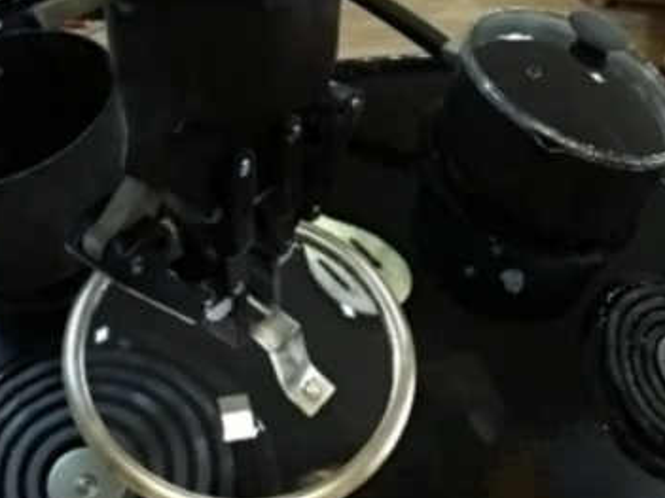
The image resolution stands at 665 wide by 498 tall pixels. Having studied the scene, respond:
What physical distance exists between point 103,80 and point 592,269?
0.422 m

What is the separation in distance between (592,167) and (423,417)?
8.42 inches

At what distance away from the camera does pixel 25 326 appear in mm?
394

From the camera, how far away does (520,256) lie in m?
0.487

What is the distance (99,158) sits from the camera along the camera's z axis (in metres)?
0.360

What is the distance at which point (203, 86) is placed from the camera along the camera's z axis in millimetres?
152

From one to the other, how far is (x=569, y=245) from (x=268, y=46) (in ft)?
1.538

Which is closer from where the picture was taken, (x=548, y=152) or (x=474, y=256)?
(x=548, y=152)

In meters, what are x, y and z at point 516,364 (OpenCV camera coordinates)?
(0.135, 0.082, 0.425)

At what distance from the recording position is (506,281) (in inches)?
18.49

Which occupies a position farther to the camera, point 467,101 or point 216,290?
point 467,101

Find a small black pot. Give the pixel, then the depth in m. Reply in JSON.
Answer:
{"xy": [542, 186], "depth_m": 0.442}

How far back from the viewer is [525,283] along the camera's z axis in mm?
471

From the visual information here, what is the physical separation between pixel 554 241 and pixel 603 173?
14.6 centimetres

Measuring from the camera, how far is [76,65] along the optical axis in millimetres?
427

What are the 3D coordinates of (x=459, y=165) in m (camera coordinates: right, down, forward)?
(0.106, -0.069, 0.497)

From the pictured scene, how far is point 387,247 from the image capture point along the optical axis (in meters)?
0.461
